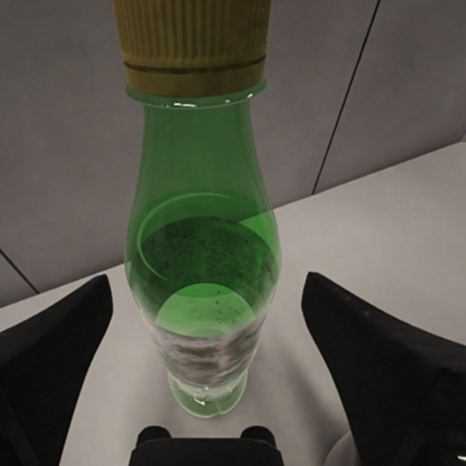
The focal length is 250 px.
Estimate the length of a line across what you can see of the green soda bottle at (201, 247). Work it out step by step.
Real size ~ 5.1 cm
Endpoints: (123, 252), (280, 244)
Size in pixels = sqrt((280 - 123)**2 + (252 - 244)**2) = 157 px
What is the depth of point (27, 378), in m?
0.068
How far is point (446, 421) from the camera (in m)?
0.056
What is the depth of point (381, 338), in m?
0.070
